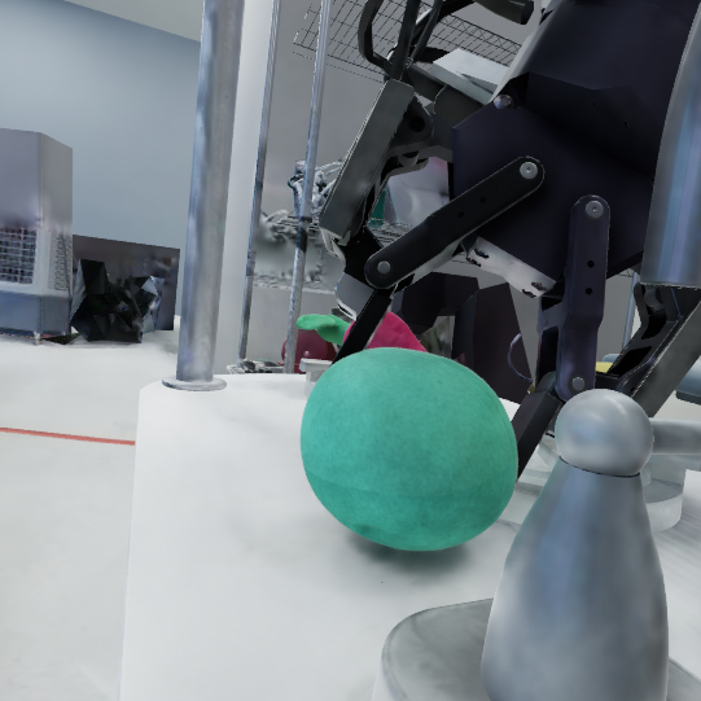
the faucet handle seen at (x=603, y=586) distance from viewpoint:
7.6 centimeters
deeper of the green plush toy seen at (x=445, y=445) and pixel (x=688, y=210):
The green plush toy seen at (x=445, y=445)
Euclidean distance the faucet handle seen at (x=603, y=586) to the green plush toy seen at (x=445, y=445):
6.6 centimeters
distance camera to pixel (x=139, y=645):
11.7 centimeters
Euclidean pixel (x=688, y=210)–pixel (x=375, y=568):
12.4 centimeters
